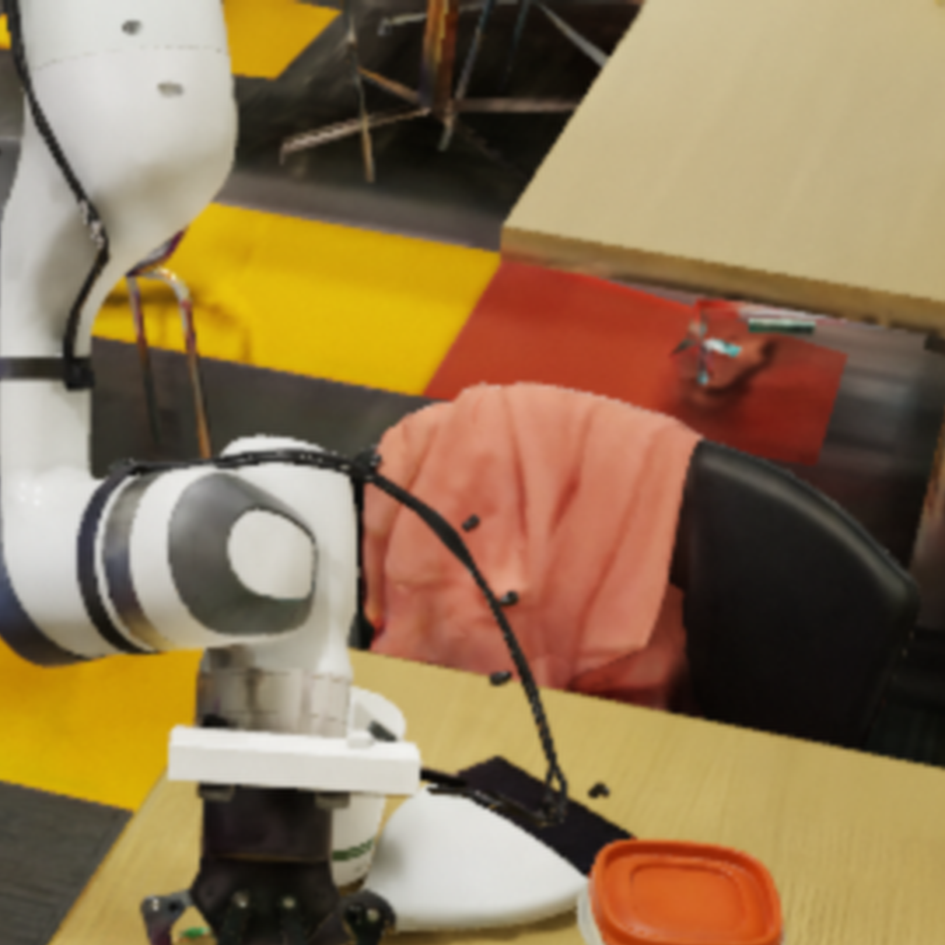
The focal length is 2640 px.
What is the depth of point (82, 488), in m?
1.439
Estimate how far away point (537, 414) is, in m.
2.072
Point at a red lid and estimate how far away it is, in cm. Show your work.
Pixel: (694, 922)
Edges: (591, 903), (779, 903)
Span in the image = 779 - 591 = 188 px
Real span: about 11.5 cm
Distance from the camera = focal length * real span / span in the image = 2640 * 11.5 / 188 = 161.5 cm
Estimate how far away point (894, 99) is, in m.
3.048
